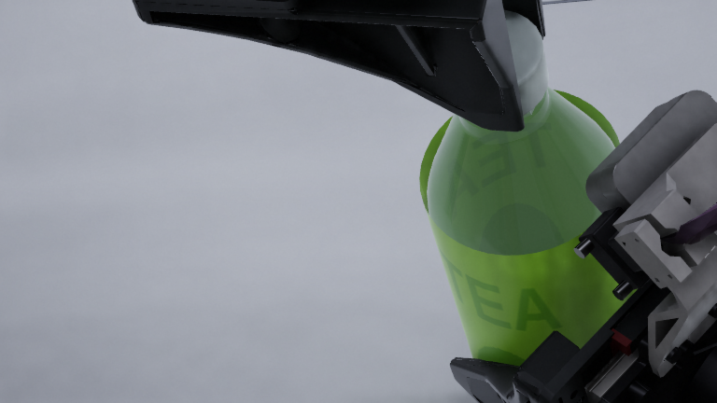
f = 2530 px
### How far is point (625, 246) from me, looking through this camera?
A. 24.6 cm
B. 70.4 cm
C. 14.5 cm
D. 41.6 cm
B

### Is the gap between the camera and point (450, 387) smaller than 41 cm?
A. Yes
B. No
B

### How far into the scene is point (377, 274), counting from the camera?
A. 175.0 cm
B. 33.1 cm
C. 100.4 cm
D. 57.6 cm
C

